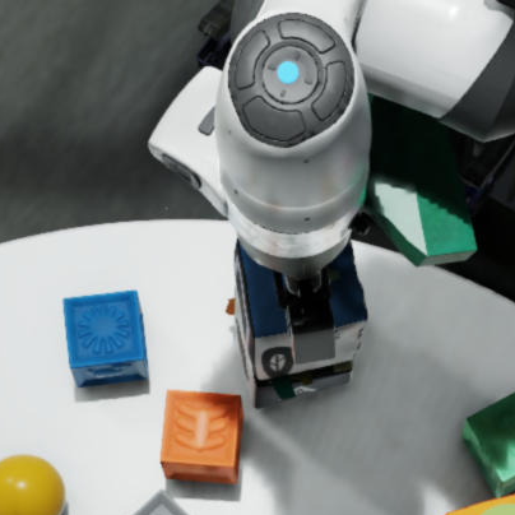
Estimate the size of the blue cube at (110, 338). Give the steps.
True size: about 5.6 cm
Endpoints: (67, 343), (145, 334)
Apparent size = sqrt((145 - 67)^2 + (343 - 334)^2) = 79 px
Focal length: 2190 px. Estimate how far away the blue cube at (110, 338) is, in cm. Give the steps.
Depth = focal length * true size / apparent size = 2190 * 5.6 / 79 = 155.2 cm
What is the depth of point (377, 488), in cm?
160.2
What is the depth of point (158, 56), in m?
2.520
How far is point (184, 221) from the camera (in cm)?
166.5
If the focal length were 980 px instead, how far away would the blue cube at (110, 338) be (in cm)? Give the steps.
Depth = focal length * true size / apparent size = 980 * 5.6 / 79 = 69.5 cm
